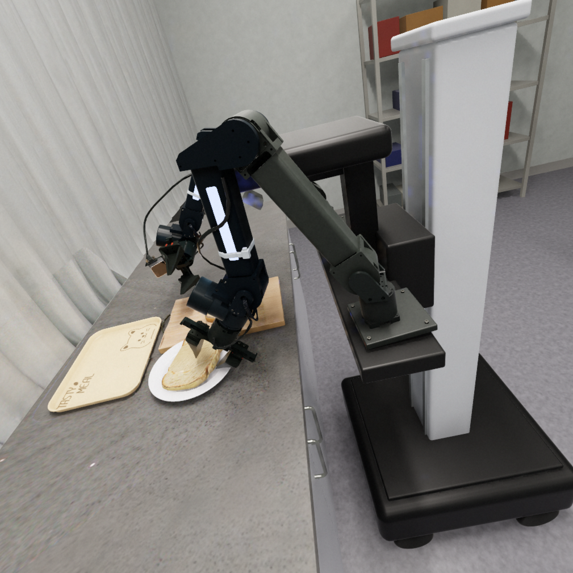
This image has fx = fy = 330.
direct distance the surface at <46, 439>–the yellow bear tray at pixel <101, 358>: 9.1 inches
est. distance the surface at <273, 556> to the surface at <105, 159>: 57.2 inches
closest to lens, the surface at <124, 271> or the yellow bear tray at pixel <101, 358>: the yellow bear tray at pixel <101, 358>
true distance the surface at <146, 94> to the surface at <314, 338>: 68.1 inches
